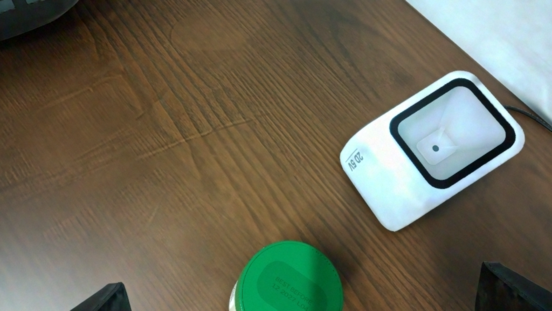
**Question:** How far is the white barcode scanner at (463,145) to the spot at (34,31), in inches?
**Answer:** roughly 17 in

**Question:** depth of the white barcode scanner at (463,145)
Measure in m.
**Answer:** roughly 0.37 m

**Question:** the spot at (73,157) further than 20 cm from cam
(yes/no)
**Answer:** yes

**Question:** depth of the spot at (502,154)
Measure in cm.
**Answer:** roughly 33 cm

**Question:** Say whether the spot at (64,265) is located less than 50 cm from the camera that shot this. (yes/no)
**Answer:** yes

